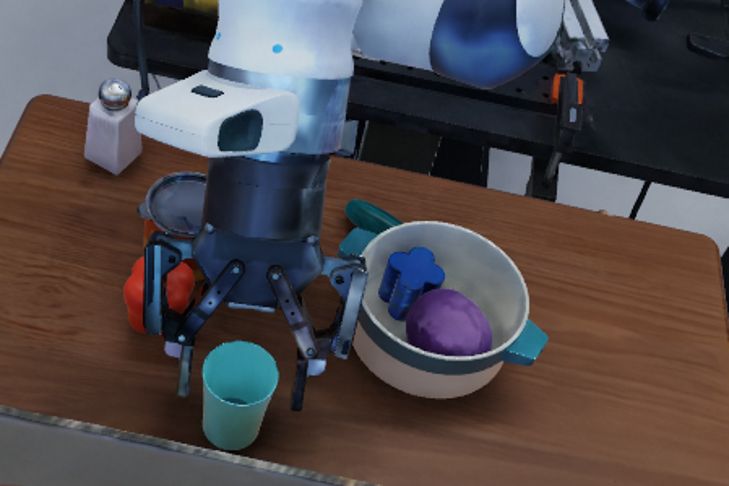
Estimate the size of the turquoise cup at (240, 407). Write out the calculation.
Physical size ≈ 7.4 cm
Endpoints: (240, 341), (240, 448)
Apparent size = 448 - 341 = 107 px
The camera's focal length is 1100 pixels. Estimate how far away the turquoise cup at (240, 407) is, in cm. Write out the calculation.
Depth = focal length * physical size / apparent size = 1100 * 7.4 / 107 = 76.1 cm
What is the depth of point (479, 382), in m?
0.78
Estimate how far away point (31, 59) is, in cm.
208.5
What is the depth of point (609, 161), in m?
0.99
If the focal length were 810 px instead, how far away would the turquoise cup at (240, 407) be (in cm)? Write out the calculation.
Depth = focal length * physical size / apparent size = 810 * 7.4 / 107 = 56.0 cm
